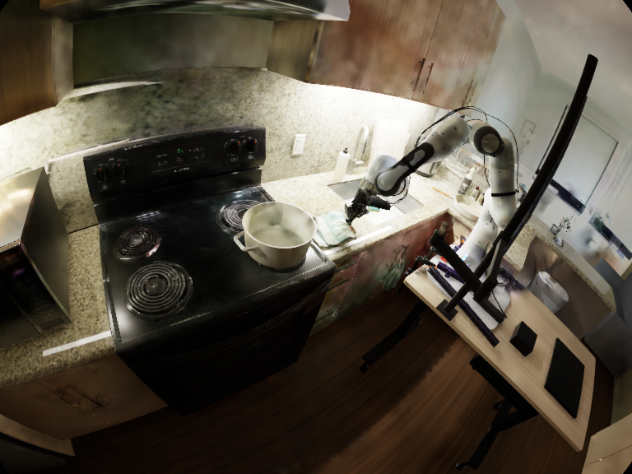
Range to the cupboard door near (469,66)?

The camera is 1.269m from the cupboard door near (469,66).

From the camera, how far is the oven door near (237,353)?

0.910m, roughly.

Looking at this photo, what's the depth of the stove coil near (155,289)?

0.686m.

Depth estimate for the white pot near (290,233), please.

Maybe 1.001m.

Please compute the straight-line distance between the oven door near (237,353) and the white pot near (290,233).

They're about 0.501m apart.

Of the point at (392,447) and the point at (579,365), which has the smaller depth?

That would be the point at (579,365).

